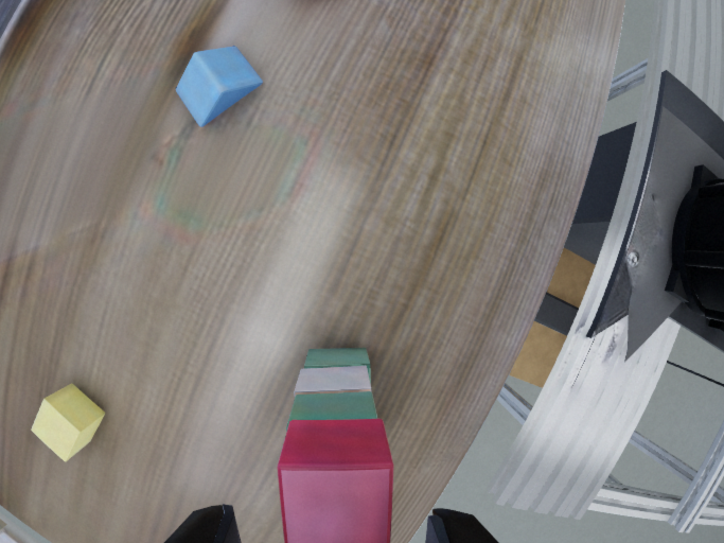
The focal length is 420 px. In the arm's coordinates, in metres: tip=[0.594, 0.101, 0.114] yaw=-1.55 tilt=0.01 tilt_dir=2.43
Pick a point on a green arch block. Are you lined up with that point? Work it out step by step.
Green arch block: at (318, 357)
Where the gripper would land: (333, 495)
Gap right in the picture ≈ -0.007 m
Gap up in the picture ≈ 0.028 m
Picture right, in the arm's axes = (cos(yaw), sin(yaw)) = (cos(-1.55), sin(-1.55)) = (0.021, -1.000)
Picture up, in the arm's axes = (-sin(yaw), cos(yaw)) = (1.000, 0.021)
Move = gap right × picture right + gap up × picture up = -0.007 × (0.021, -1.000) + 0.028 × (1.000, 0.021) = (0.028, 0.008) m
Goal = tip + move = (0.594, 0.101) + (0.028, 0.008) = (0.622, 0.109) m
Length of the move = √(0.028² + 0.008²) = 0.029 m
Lined up (within 0.02 m)? 0.029 ≥ 0.02, so no
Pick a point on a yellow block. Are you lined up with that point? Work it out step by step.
Yellow block: at (64, 409)
Where the gripper would land: (333, 495)
Gap right in the picture ≈ -0.152 m
Gap up in the picture ≈ -0.009 m (as if seen from straight overhead; perspective puts the point's pixel above the landing spot)
Picture right, in the arm's axes = (cos(yaw), sin(yaw)) = (cos(-1.55), sin(-1.55)) = (0.021, -1.000)
Picture up, in the arm's axes = (-sin(yaw), cos(yaw)) = (1.000, 0.021)
Move = gap right × picture right + gap up × picture up = -0.152 × (0.021, -1.000) + (-0.009) × (1.000, 0.021) = (-0.012, 0.152) m
Goal = tip + move = (0.594, 0.101) + (-0.012, 0.152) = (0.582, 0.253) m
Length of the move = √((-0.012)² + 0.152²) = 0.152 m
Lined up (within 0.02 m)? 0.152 ≥ 0.02, so no
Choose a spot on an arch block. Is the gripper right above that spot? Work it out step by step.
Arch block: at (310, 380)
Where the gripper would land: (333, 495)
Gap right in the picture ≈ -0.009 m
Gap up in the picture ≈ 0.027 m
Picture right, in the arm's axes = (cos(yaw), sin(yaw)) = (cos(-1.55), sin(-1.55)) = (0.021, -1.000)
Picture up, in the arm's axes = (-sin(yaw), cos(yaw)) = (1.000, 0.021)
Move = gap right × picture right + gap up × picture up = -0.009 × (0.021, -1.000) + 0.027 × (1.000, 0.021) = (0.027, 0.010) m
Goal = tip + move = (0.594, 0.101) + (0.027, 0.010) = (0.621, 0.111) m
Length of the move = √(0.027² + 0.010²) = 0.029 m
Lined up (within 0.02 m)? 0.029 ≥ 0.02, so no
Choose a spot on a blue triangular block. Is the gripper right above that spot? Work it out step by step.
Blue triangular block: at (221, 76)
Where the gripper would land: (333, 495)
Gap right in the picture ≈ -0.056 m
Gap up in the picture ≈ 0.166 m
Picture right, in the arm's axes = (cos(yaw), sin(yaw)) = (cos(-1.55), sin(-1.55)) = (0.021, -1.000)
Picture up, in the arm's axes = (-sin(yaw), cos(yaw)) = (1.000, 0.021)
Move = gap right × picture right + gap up × picture up = -0.056 × (0.021, -1.000) + 0.166 × (1.000, 0.021) = (0.165, 0.059) m
Goal = tip + move = (0.594, 0.101) + (0.165, 0.059) = (0.759, 0.160) m
Length of the move = √(0.165² + 0.059²) = 0.175 m
Lined up (within 0.02 m)? 0.175 ≥ 0.02, so no
